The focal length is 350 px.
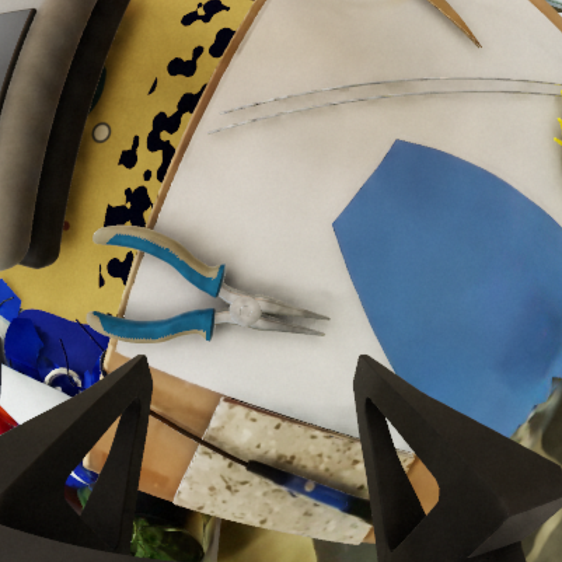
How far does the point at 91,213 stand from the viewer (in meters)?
0.484

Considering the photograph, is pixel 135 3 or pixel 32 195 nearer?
pixel 32 195

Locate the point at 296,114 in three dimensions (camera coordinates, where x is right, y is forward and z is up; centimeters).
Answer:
(1.0, 19.5, 10.1)

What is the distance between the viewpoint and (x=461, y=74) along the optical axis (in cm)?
19.2

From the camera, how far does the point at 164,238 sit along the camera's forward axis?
0.192 meters

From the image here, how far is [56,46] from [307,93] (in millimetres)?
336

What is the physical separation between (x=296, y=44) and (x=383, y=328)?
0.193 metres

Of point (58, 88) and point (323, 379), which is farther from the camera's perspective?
point (58, 88)

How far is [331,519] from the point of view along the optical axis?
0.839 feet

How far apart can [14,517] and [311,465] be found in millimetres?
239

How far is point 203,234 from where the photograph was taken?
206mm

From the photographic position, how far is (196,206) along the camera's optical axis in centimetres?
20.2

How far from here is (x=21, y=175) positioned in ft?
1.040

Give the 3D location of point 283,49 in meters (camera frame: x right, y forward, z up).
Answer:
(0.004, 0.185, 0.145)

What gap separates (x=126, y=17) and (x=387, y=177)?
0.530 metres

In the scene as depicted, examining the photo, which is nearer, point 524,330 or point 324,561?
point 524,330

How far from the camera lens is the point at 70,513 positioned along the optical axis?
5.0cm
